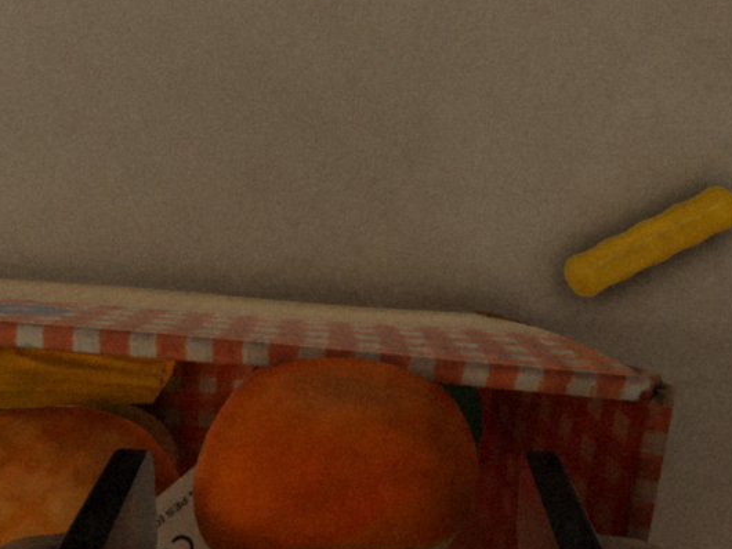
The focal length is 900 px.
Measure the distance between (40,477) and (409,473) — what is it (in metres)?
0.094

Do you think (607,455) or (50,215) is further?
(50,215)

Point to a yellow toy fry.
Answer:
(594, 275)

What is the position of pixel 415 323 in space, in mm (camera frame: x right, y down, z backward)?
(12, 12, -220)

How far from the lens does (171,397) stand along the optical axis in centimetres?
27.7

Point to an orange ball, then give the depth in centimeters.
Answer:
(366, 487), 15.2 centimeters

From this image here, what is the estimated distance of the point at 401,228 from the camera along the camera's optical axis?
0.269 meters

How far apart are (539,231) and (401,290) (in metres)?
0.045

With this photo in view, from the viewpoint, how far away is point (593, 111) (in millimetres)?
261

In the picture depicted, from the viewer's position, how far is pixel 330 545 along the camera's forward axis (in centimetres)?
15.4

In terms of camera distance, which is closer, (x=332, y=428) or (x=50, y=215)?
(x=332, y=428)

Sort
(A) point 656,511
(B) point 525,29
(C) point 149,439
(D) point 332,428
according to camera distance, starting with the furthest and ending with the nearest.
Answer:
(A) point 656,511 → (B) point 525,29 → (C) point 149,439 → (D) point 332,428

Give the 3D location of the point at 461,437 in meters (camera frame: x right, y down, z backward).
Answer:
(0.018, 0.030, -0.167)

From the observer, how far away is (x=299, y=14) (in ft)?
0.825

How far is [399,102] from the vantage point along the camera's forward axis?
259 millimetres

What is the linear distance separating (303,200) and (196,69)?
0.048 metres

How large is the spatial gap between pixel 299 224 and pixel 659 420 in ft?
0.414

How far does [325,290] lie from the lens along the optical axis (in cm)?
27.4

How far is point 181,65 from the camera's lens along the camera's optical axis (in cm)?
25.5
